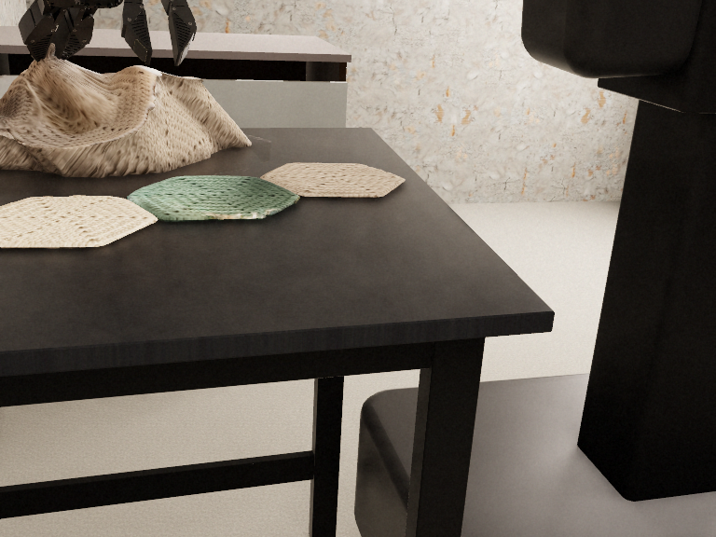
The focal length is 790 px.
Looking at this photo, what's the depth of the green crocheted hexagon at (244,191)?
0.852 metres
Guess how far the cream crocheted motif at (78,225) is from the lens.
0.721 metres
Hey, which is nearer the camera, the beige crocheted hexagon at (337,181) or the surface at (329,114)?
the beige crocheted hexagon at (337,181)
